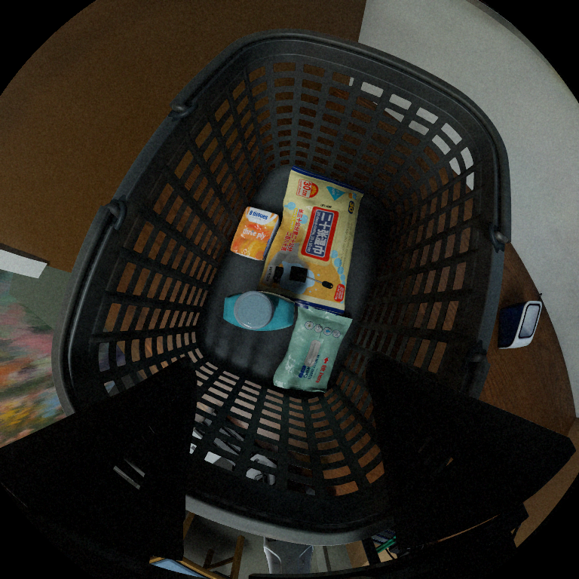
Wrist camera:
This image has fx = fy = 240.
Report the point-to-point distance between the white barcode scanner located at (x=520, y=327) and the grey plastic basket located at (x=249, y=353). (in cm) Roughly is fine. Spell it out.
fifty-five centimetres

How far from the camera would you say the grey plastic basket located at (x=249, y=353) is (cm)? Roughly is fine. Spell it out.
thirty-six centimetres

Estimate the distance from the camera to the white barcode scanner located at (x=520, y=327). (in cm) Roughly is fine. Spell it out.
thirty-three centimetres

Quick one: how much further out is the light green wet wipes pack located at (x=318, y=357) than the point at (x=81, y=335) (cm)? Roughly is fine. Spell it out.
twenty centimetres

